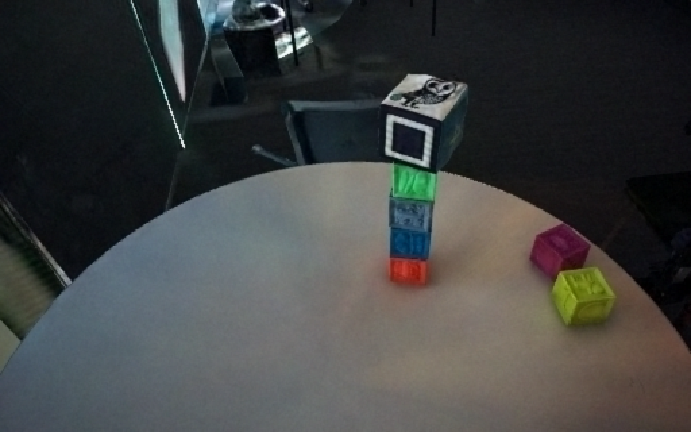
Looking at the yellow green block located at (x=586, y=297), how wide is it?
[A] 3.2 inches [B] 6.1 inches
=> [A]
Would the red orange block located at (x=419, y=274) go between two walls 0.93 inches apart?
[A] No [B] Yes
=> [A]
Which has the lower depth value, the grey block located at (x=419, y=218) or the patterned toy block located at (x=413, y=126)?
[A] the patterned toy block [B] the grey block
=> [A]
How much is the distance from the dark blue block located at (x=404, y=247) to the yellow green block located at (x=586, y=297)?
[A] 71.1 inches [B] 36.5 inches [C] 18.7 inches [D] 9.6 inches
=> [D]
